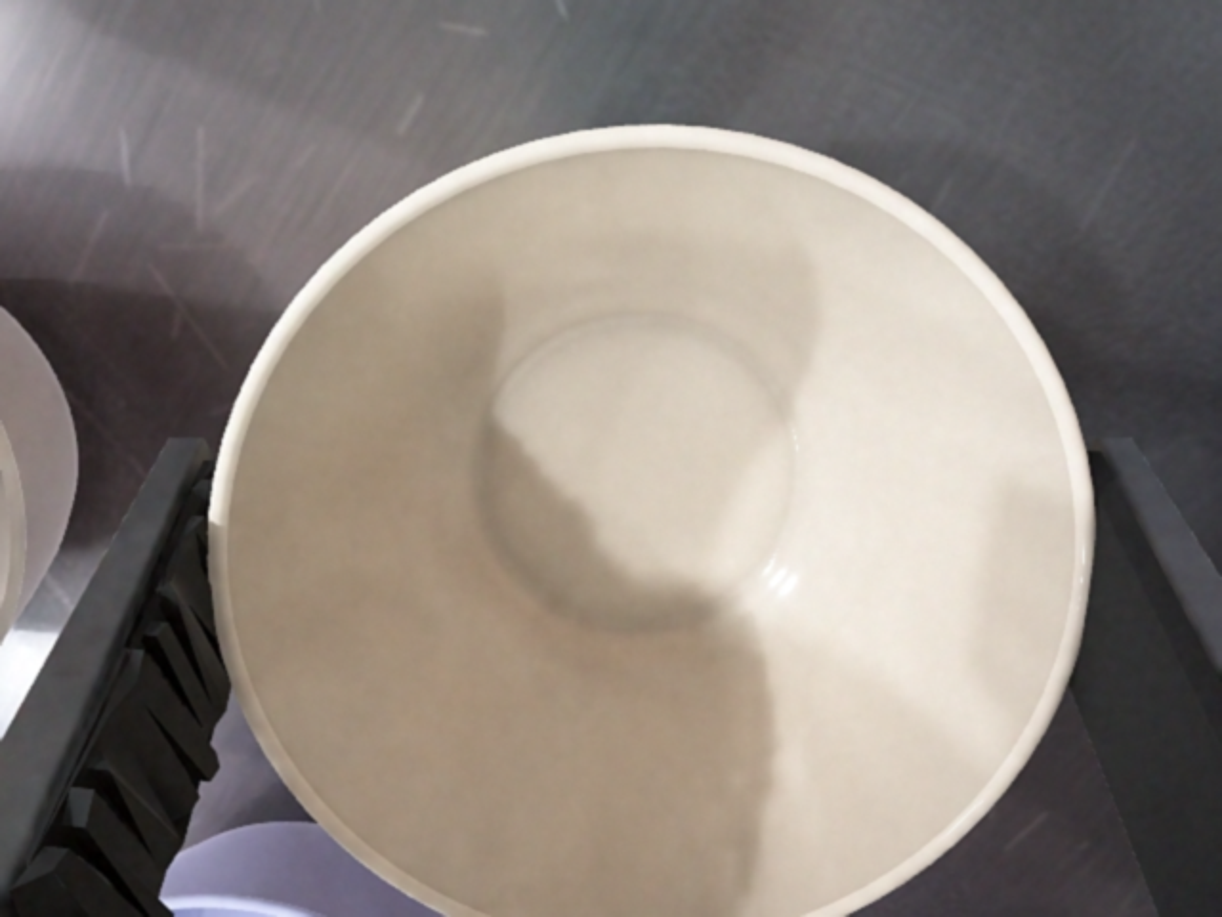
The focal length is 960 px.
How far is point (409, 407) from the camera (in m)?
0.128
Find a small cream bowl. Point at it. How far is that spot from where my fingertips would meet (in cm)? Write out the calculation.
Where the fingertips would meet: at (647, 505), depth ≈ 11.0 cm
Small cream bowl: at (709, 543), depth ≈ 14.5 cm
Forward = object depth - fingertip depth = 14.5 - 11.0 = 3.5 cm
Right of the fingertips ≈ 1.1 cm
Down from the fingertips ≈ 0.7 cm
Distance = √(forward² + right² + down²) = √(3.5² + 1.1² + 0.7²) = 3.7 cm
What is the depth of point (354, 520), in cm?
12.3
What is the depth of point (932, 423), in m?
0.119
